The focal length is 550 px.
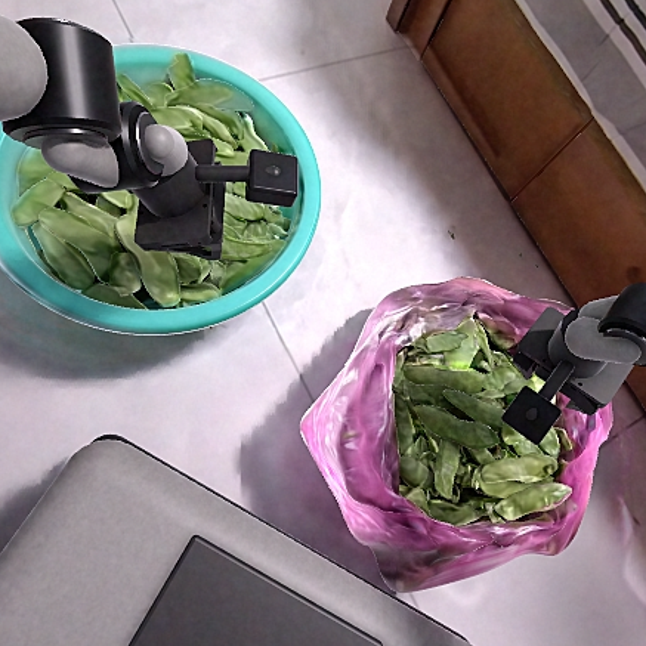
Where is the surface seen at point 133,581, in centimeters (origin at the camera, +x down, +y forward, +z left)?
(22.0, 49.5, 16.1)

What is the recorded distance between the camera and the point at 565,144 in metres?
0.830

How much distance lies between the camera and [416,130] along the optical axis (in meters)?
0.989

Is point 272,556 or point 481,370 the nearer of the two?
point 272,556

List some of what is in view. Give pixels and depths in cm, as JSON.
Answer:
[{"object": "green pod", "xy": [441, 420], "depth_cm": 70.4}]

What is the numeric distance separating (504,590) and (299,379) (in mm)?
395

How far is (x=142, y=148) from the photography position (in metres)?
0.362

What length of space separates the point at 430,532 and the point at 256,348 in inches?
13.28

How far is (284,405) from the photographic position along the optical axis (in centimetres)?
77.5

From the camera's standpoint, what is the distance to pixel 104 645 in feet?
1.564

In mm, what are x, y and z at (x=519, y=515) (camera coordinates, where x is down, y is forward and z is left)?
(229, 673, -237)

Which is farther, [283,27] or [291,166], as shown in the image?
[283,27]

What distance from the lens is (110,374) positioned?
29.07 inches

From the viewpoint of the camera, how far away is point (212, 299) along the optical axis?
25.09 inches

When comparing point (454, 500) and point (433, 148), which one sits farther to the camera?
point (433, 148)

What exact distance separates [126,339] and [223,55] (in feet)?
1.751

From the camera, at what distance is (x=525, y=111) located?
87.2cm

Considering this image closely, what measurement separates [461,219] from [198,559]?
2.245ft
